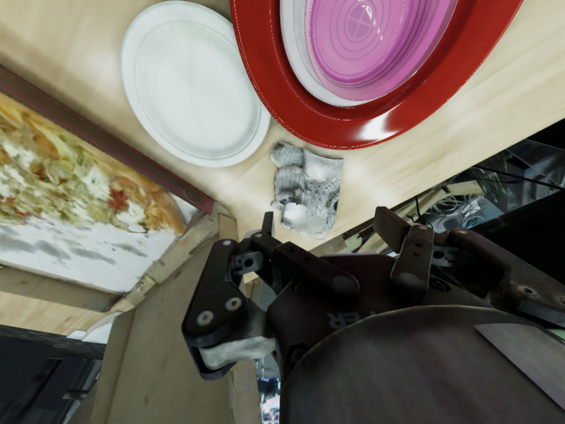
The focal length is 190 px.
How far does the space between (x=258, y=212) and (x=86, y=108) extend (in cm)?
25.7

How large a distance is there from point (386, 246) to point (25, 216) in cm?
189.8

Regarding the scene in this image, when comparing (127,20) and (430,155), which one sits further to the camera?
(430,155)

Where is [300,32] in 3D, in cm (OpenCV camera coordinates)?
(1.7, -17.4, 18.1)

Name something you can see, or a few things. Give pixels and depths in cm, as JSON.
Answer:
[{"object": "white plate", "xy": [180, 84], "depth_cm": 20.3}, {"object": "grey knitted cloth", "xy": [296, 186], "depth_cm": 29.7}]

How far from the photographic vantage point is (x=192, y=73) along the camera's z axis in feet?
0.650

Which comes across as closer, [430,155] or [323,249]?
[430,155]

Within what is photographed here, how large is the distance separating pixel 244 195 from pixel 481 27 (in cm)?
32.8

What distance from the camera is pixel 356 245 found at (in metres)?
1.637

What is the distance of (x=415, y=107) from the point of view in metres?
0.223

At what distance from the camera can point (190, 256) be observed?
1.266ft

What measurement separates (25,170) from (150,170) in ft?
0.554

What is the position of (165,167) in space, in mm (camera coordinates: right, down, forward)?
(-174, -67, 276)

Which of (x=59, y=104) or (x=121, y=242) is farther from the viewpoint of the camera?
(x=121, y=242)

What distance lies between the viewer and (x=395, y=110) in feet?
0.743

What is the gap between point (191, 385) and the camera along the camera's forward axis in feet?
0.832

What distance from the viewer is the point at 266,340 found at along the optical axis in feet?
0.218

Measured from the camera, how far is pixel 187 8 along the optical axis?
0.160 meters
